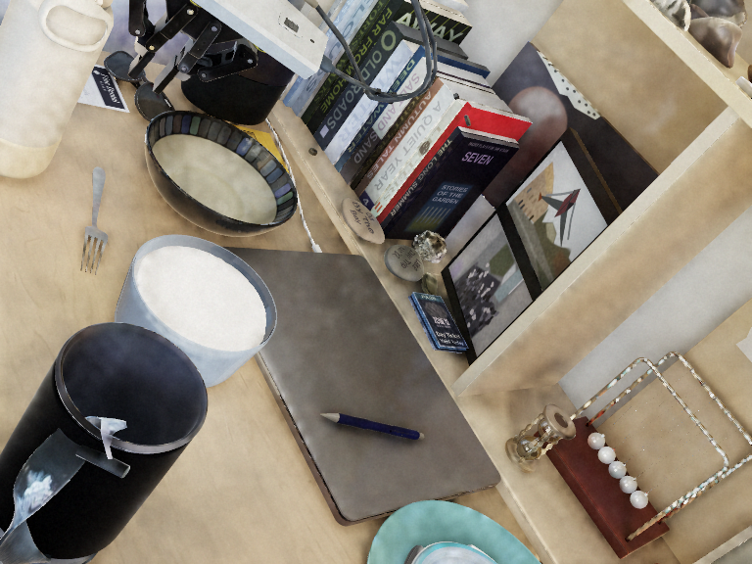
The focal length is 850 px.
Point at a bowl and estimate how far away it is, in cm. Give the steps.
Location: (233, 179)
Edges: (145, 129), (285, 222)
Apparent span = sqrt((285 - 145)**2 + (222 - 129)**2) = 168 px
True span ~ 19.6 cm
Depth = focal length * true span / apparent span = 850 * 19.6 / 168 = 99.2 cm
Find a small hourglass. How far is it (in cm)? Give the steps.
Location: (556, 431)
Edges: (511, 462), (567, 414)
Apparent span = sqrt((567 - 511)**2 + (462 - 414)**2) = 74 px
True span ~ 8.8 cm
Depth = focal length * true span / apparent span = 850 * 8.8 / 74 = 101.1 cm
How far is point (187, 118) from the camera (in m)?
1.062
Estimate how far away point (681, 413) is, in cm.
107.9
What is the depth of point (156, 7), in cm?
125.6
